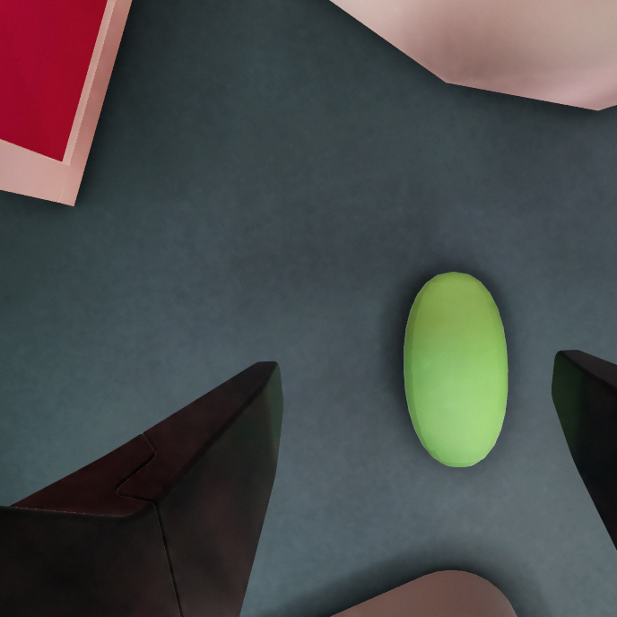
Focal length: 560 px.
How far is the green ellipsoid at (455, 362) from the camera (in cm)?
17.4
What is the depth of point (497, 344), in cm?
17.2
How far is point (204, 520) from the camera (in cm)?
6.9
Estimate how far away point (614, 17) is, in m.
0.13
